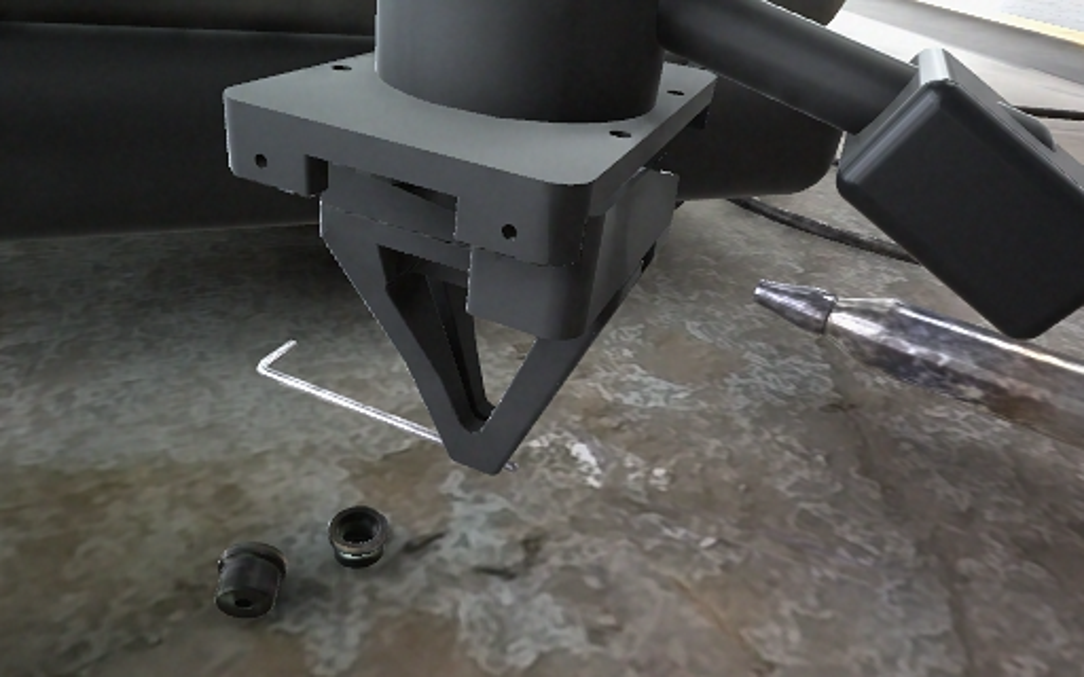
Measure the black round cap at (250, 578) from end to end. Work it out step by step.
True size ≈ 1.9 cm
Opposite edges: (246, 617), (255, 542)
Size in the image = sqrt((255 - 246)^2 + (617 - 542)^2) = 76 px
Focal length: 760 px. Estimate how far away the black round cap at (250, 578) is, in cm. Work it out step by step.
Distance from the camera = focal length * true size / size in the image = 760 * 1.9 / 76 = 19.0 cm
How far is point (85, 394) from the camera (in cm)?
26.3
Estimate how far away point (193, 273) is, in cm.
34.3
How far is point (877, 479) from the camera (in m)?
0.277
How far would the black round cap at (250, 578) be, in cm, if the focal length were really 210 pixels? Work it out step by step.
Distance from the camera = focal length * true size / size in the image = 210 * 1.9 / 76 = 5.2 cm
